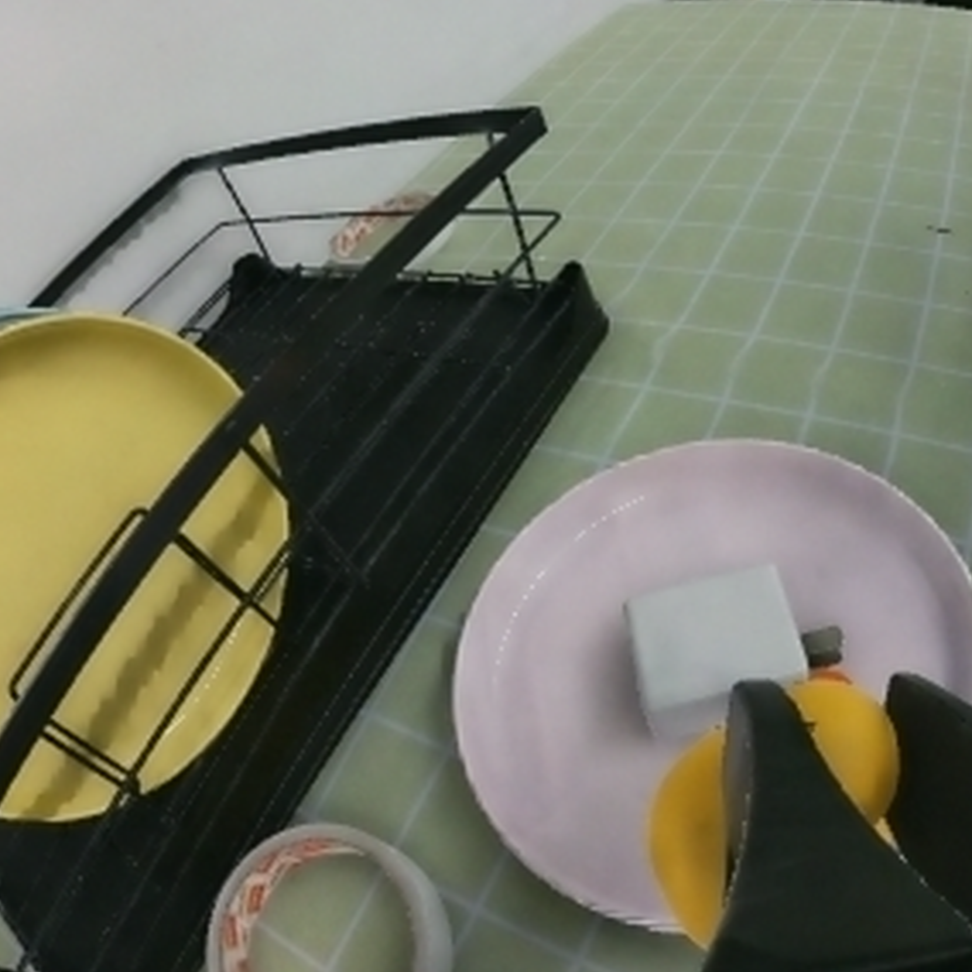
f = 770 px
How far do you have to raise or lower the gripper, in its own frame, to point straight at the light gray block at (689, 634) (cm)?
4.3 cm down.

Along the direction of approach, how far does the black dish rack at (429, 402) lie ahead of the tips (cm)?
27.9 cm.

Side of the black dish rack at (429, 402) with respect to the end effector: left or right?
Left.

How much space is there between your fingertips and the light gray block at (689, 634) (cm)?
12.3 cm.

